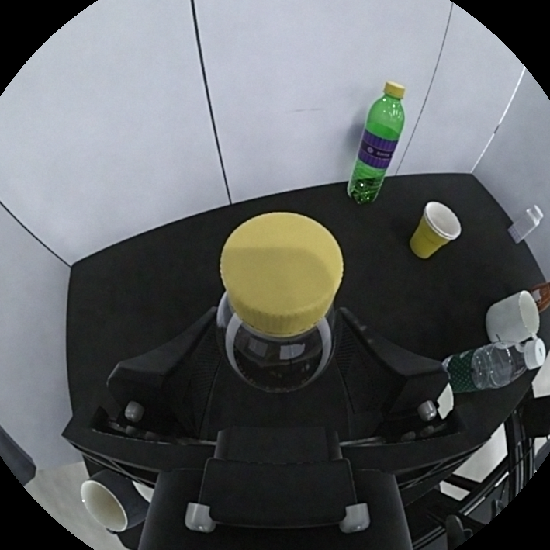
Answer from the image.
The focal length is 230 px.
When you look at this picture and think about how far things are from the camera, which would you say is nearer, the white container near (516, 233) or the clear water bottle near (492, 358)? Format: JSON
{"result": "clear water bottle"}

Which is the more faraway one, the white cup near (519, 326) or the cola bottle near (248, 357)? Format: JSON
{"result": "white cup"}

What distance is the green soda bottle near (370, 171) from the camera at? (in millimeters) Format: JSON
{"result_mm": 337}

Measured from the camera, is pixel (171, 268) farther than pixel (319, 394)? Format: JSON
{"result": true}

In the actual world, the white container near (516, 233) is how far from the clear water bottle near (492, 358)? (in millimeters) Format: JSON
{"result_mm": 546}

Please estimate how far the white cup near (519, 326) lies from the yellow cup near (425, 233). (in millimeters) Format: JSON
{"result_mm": 246}

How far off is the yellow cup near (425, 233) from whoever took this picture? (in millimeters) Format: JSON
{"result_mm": 312}

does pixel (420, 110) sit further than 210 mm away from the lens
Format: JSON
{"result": true}

